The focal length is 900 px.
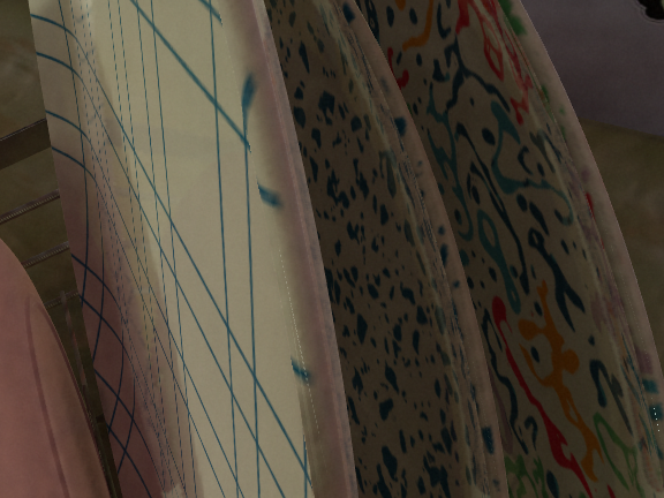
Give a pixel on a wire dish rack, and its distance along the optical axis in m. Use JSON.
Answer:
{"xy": [39, 141], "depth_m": 0.337}

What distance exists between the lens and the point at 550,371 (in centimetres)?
17.4

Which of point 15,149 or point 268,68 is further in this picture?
point 15,149

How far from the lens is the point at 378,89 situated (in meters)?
0.152

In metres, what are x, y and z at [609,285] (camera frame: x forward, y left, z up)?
(0.136, -0.042, -0.005)

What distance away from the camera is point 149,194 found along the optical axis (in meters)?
0.179

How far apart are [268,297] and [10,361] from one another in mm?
126

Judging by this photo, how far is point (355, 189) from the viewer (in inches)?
7.27

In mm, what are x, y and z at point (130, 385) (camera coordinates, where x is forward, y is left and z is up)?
(280, 63, -42)

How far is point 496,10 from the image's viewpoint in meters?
0.141

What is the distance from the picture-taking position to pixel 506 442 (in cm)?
20.5

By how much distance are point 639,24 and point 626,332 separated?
25.4 cm

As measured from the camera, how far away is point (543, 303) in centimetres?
16.8

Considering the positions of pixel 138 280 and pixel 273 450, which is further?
pixel 138 280

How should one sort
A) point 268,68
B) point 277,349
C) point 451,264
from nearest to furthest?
point 268,68 → point 277,349 → point 451,264

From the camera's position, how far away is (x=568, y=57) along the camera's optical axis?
0.386m

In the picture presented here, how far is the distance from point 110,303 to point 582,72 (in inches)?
8.93

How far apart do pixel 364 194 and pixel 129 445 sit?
5.67 inches
